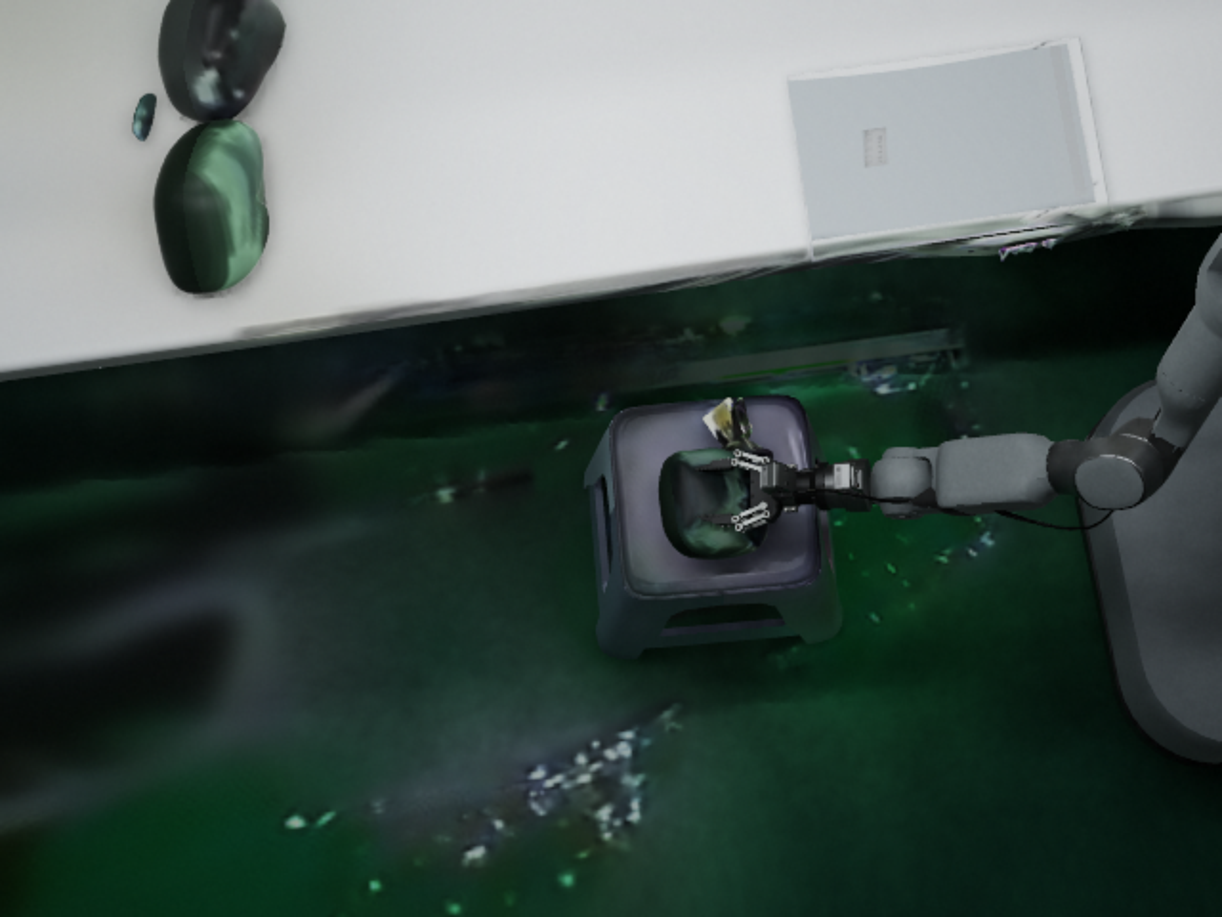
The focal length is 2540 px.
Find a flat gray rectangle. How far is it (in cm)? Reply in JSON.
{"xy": [978, 167], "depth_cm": 356.3}
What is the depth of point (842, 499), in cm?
352.8
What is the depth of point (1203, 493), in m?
3.87
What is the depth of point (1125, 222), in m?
3.57
